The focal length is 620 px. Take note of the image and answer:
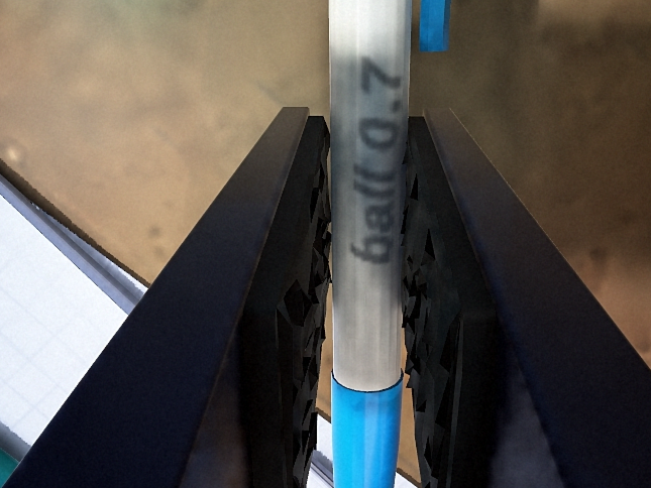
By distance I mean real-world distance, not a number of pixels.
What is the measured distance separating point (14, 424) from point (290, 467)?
4.60 inches

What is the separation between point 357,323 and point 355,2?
40mm

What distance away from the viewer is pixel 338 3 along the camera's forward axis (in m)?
0.072

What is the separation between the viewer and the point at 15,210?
121mm

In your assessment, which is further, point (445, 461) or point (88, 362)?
point (88, 362)

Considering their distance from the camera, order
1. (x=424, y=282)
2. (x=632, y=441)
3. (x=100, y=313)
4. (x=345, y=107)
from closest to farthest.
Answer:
(x=632, y=441), (x=424, y=282), (x=345, y=107), (x=100, y=313)

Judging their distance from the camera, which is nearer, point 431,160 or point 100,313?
point 431,160

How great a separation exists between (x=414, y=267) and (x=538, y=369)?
3.0 cm

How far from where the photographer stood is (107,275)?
0.129 m

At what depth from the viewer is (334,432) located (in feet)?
0.305

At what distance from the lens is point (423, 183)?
59 mm

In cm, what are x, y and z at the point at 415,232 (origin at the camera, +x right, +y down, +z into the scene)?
(0.9, -0.1, 6.4)

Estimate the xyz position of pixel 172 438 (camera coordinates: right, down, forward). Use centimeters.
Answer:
(-0.6, 0.8, 2.6)

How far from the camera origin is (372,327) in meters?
0.084

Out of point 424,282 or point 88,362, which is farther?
point 88,362

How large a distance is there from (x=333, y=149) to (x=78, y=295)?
73 millimetres

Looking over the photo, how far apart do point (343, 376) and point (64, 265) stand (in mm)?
66

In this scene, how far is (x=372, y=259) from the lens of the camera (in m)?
0.080

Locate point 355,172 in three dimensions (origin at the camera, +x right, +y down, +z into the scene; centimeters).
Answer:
(0.4, -0.9, 7.7)

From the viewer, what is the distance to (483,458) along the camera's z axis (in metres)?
0.039

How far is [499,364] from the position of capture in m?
0.035

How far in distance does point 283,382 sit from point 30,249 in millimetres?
101

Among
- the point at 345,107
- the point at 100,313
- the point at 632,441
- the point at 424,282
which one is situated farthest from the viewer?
the point at 100,313
